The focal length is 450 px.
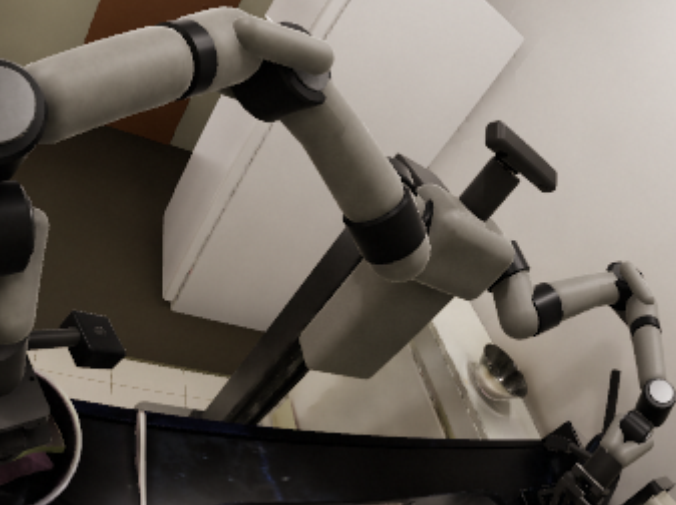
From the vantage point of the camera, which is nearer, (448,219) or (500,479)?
(448,219)

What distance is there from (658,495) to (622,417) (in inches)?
9.18

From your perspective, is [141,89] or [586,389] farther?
[586,389]

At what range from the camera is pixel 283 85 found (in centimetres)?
37.1

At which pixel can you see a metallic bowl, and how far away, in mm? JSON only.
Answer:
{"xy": [492, 377], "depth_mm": 987}

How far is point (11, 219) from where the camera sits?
0.19m

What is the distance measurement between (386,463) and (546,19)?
5.244 feet

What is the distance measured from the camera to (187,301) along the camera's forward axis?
184.0cm

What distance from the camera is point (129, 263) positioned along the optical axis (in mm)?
1911

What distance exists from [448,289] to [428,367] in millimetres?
472

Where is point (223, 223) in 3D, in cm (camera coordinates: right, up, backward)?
(-42.5, 11.3, -163.4)

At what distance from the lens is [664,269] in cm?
92.6

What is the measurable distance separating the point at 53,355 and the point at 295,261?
104.0 centimetres

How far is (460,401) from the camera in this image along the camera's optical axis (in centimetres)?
100.2

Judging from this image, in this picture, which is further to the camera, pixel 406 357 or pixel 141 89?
pixel 406 357

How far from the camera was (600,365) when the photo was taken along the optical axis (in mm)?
999

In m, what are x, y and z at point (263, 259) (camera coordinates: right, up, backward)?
(-0.303, -0.028, -1.808)

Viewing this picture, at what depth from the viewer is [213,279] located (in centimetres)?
180.1
